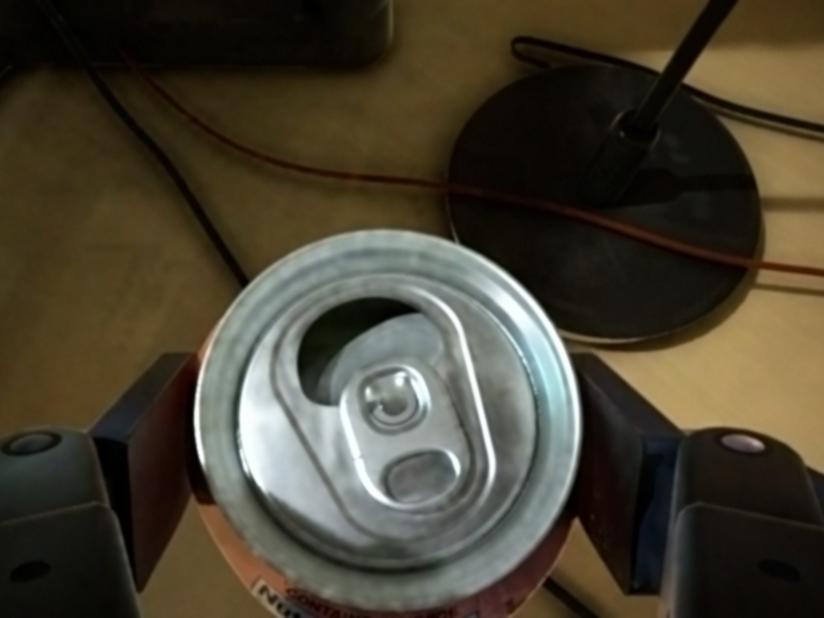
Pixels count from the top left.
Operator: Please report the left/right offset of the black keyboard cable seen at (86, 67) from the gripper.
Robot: left by 12.0 cm
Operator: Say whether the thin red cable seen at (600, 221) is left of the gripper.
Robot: nope
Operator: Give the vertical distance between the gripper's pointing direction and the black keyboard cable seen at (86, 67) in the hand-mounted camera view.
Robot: up by 7.8 cm
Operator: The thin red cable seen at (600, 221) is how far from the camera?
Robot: 25.5 cm
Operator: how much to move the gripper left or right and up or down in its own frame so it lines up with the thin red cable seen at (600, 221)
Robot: right by 8.9 cm; up by 1.7 cm
